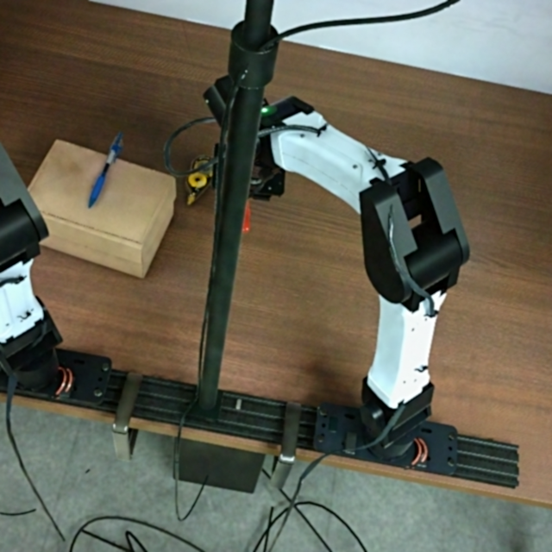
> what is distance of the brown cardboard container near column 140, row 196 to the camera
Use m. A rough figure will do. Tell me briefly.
I'd say 1.2 m.
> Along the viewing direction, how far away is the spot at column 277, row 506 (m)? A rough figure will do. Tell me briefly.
It's about 1.8 m away.
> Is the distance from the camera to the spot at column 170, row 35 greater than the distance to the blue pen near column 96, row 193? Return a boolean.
true
